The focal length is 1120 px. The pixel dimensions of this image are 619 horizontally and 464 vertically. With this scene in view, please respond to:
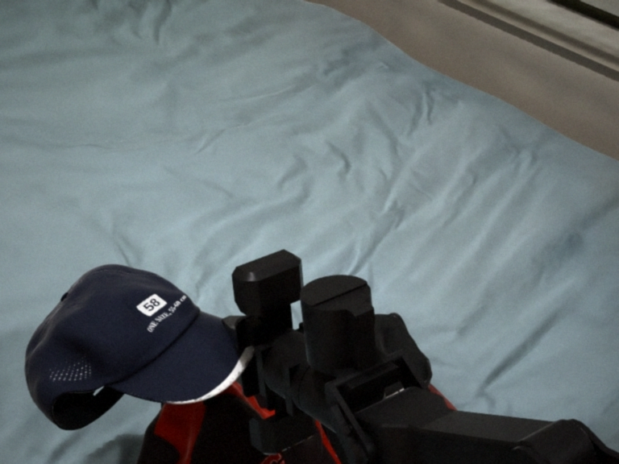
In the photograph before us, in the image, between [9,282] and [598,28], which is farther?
[598,28]

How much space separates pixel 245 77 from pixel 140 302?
961 mm

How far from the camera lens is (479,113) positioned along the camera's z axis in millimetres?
1872

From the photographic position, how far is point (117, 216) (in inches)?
63.13

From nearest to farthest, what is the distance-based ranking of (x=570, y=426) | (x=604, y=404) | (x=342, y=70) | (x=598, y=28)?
(x=570, y=426) → (x=604, y=404) → (x=342, y=70) → (x=598, y=28)

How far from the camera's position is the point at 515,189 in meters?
1.70

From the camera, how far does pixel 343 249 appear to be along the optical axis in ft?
5.19

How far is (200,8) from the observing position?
214.3 cm

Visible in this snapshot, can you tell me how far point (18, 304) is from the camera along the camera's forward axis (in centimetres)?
145.3

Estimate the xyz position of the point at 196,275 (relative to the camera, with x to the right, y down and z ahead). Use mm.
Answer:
(-154, 60, 1518)

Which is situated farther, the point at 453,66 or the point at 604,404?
the point at 453,66

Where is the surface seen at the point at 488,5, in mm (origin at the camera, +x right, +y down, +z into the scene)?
(379, -479, 2358)

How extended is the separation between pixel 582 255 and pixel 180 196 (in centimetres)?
58.4

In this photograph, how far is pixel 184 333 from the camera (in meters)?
1.04

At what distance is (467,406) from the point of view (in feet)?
4.49

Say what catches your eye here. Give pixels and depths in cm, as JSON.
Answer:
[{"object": "navy cap", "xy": [187, 345], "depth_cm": 103.2}]

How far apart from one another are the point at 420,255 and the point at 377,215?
108 mm

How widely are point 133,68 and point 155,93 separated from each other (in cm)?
10.3
